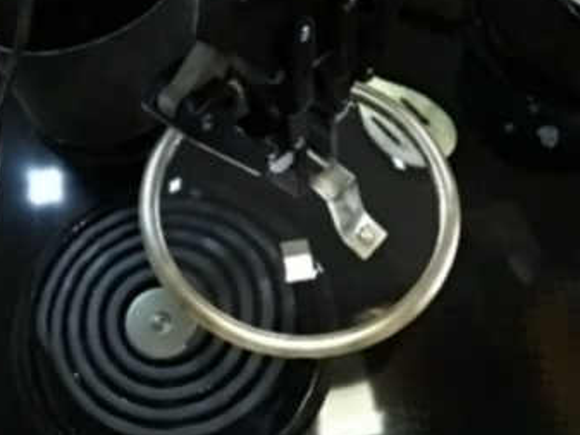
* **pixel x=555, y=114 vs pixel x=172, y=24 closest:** pixel x=172, y=24
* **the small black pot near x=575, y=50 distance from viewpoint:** 39.1cm
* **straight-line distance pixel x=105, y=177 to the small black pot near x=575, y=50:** 39.6cm
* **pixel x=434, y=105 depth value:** 43.8cm
